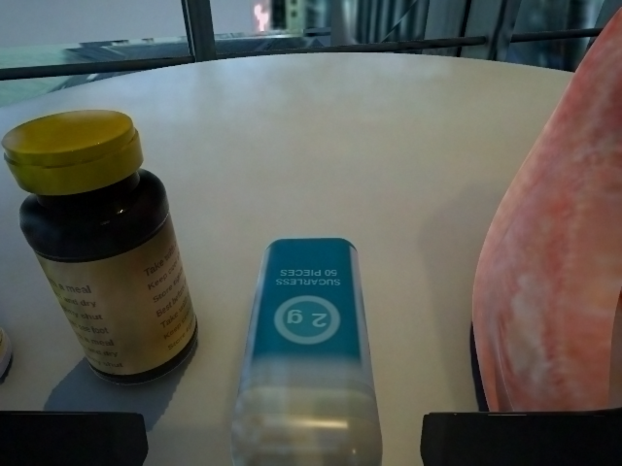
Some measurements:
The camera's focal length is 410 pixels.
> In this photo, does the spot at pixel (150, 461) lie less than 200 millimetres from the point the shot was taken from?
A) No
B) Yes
B) Yes
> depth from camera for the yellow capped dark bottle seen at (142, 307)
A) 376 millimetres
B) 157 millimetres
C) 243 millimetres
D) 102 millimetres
B) 157 millimetres
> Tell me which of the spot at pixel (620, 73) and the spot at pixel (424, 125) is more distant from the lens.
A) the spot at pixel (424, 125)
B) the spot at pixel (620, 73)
A) the spot at pixel (424, 125)
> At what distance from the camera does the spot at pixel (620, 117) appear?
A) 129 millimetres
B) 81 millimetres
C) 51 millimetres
A) 129 millimetres
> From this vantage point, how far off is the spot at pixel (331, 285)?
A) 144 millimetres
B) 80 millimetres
A) 144 millimetres
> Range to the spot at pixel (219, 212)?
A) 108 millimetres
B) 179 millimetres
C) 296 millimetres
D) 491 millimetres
C) 296 millimetres
